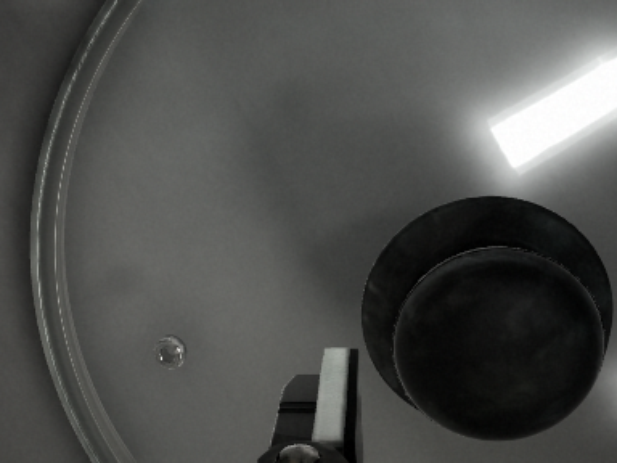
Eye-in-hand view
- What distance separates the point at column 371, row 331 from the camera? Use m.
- 0.21 m.
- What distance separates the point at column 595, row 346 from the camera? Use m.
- 0.18 m.
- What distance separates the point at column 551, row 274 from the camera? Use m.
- 0.18 m.
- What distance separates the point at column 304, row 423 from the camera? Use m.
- 0.13 m.
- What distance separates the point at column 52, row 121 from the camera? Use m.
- 0.22 m.
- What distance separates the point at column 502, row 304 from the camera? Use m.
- 0.18 m.
